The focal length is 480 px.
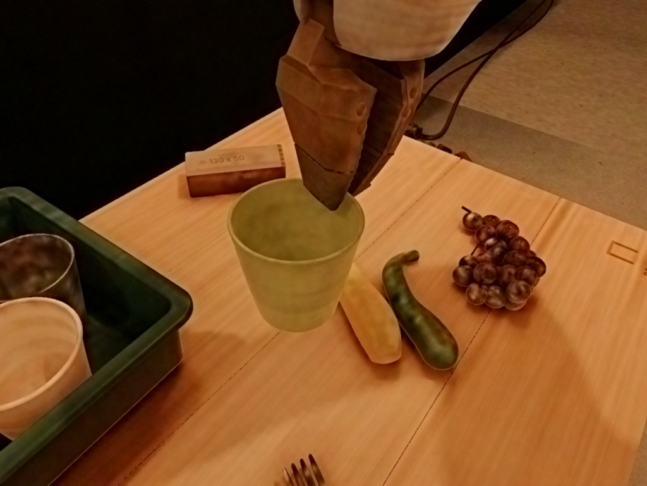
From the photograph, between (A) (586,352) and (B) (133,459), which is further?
(A) (586,352)

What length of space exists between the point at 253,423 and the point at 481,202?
1.319ft

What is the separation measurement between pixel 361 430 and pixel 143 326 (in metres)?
0.219

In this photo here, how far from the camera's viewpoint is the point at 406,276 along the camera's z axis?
1.699 ft

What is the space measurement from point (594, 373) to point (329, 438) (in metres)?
0.254

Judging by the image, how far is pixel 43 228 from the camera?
0.466 meters

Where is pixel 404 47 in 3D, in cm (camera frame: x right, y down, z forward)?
(3.7, -8.8, 21.6)

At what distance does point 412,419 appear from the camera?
0.398 metres

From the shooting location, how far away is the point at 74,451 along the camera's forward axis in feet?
1.146

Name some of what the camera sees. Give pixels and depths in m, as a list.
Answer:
- green cup (288,253): 0.341 m
- dark green curved vegetable (423,322): 0.435 m
- rectangular block (228,164): 0.596 m
- dark purple grapes (517,267): 0.493 m

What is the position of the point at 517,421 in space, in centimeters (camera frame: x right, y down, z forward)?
(16.3, 15.0, 40.1)

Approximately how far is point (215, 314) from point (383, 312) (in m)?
0.166

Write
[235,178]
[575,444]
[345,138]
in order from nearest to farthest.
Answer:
[345,138] < [575,444] < [235,178]

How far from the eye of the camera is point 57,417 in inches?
12.10

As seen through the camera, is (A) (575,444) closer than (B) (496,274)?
Yes

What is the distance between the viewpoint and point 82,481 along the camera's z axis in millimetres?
353

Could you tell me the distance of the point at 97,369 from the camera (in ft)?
1.367

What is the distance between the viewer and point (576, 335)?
0.469 meters
